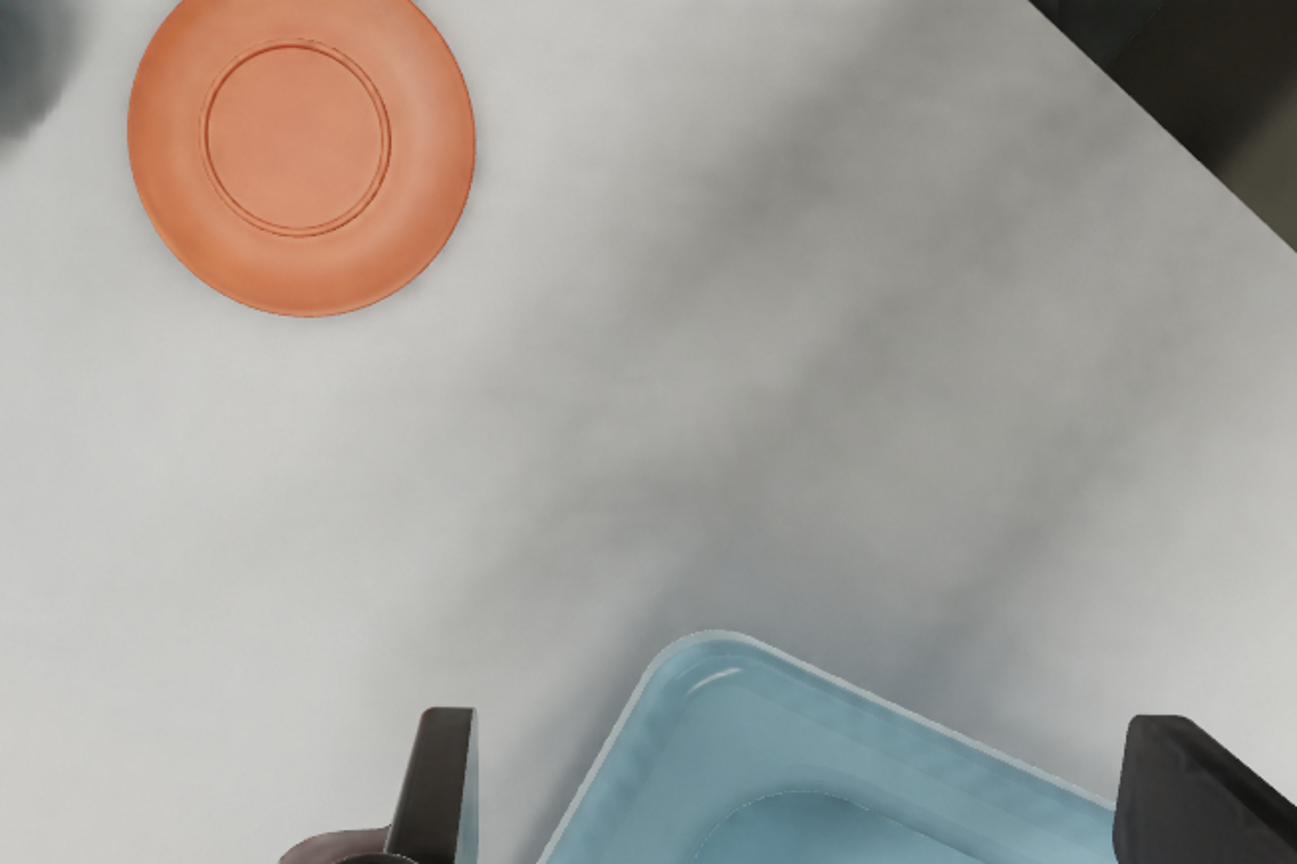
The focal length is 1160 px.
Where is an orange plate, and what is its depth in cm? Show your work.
Location: (316, 98)
Endpoints: (129, 157), (474, 157)
Span in the image = 474 - 129 = 345 px
Physical span ≈ 9.6 cm
Distance from the camera = focal length * physical span / span in the image = 1160 * 9.6 / 345 = 32.3 cm
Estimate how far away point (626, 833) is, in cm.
25.7
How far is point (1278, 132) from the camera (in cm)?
94.4
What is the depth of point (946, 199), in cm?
32.6
